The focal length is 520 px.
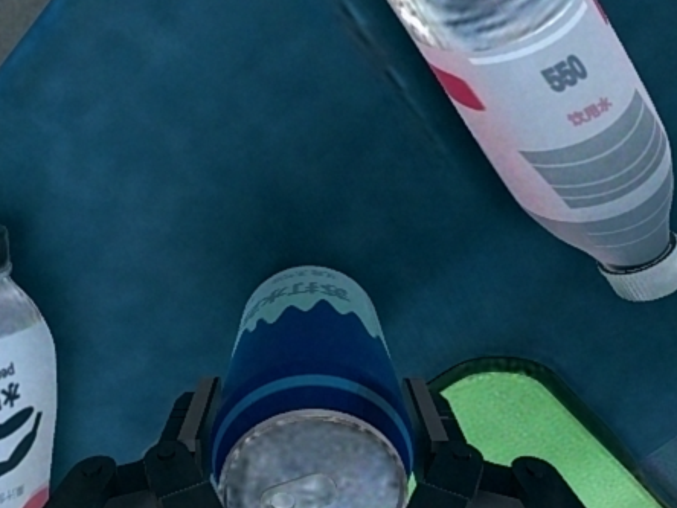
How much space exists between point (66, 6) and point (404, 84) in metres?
0.148

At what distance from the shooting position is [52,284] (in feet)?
0.804

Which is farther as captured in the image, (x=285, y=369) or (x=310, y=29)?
(x=310, y=29)

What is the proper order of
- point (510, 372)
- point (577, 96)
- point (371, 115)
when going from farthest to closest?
point (510, 372)
point (371, 115)
point (577, 96)

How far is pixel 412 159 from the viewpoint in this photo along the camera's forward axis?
238 millimetres

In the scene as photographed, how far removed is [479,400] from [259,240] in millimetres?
141

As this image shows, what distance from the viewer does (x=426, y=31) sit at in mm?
183

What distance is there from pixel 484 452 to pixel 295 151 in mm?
188

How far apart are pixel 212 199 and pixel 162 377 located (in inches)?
3.88

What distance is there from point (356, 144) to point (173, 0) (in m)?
0.099

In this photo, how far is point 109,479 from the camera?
0.132m

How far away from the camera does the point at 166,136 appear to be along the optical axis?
0.746ft

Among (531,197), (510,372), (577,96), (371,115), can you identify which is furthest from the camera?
(510,372)

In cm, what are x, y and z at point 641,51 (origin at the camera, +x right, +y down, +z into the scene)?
(13.1, -8.8, 23.0)

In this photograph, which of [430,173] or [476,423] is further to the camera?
[476,423]

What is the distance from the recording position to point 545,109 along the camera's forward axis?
0.588ft

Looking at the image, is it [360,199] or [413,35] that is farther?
[360,199]

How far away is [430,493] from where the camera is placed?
0.126 meters

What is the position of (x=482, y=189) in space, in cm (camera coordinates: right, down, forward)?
(6.6, -3.0, 24.5)

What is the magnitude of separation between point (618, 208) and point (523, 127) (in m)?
0.046

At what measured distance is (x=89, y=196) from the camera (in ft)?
0.765

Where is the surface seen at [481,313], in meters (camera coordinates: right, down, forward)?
(0.070, 0.029, 0.264)

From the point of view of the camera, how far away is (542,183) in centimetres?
19.6
